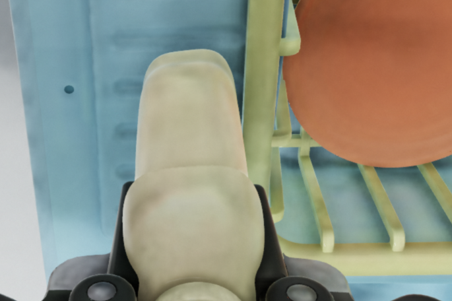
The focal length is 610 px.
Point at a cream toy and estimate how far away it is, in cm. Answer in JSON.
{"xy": [215, 259], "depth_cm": 10.9}
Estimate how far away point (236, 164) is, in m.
0.125
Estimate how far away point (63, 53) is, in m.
0.188
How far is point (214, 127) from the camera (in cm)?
13.0
